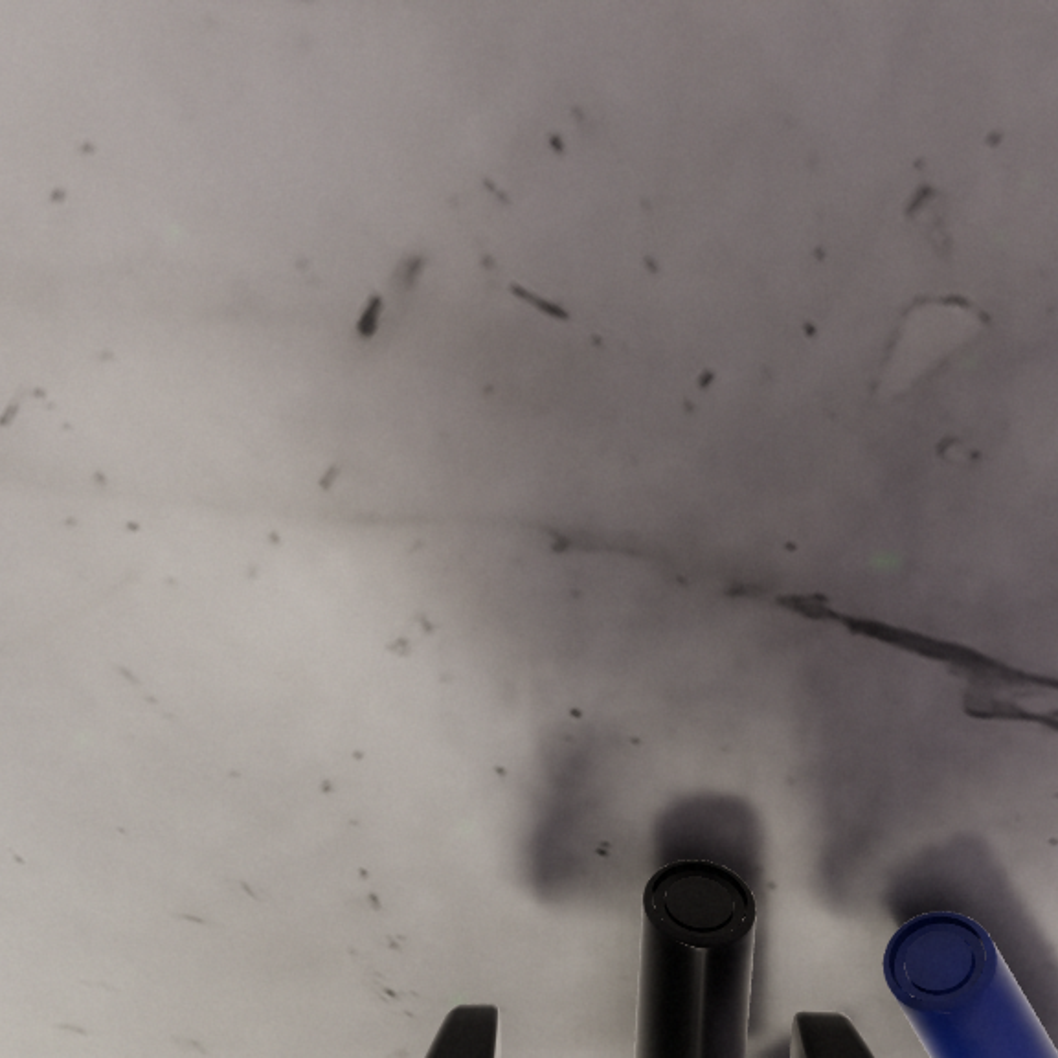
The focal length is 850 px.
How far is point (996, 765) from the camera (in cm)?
9.6
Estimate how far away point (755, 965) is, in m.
0.11
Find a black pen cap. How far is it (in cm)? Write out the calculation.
Position in the image: (715, 963)
Edge pixels: (639, 957), (753, 963)
Apparent size = sqrt((753 - 639)^2 + (963 - 957)^2) = 114 px
Actual size ≈ 1.3 cm
Distance = focal length * actual size / apparent size = 850 * 1.3 / 114 = 9.7 cm
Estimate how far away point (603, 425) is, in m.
0.09
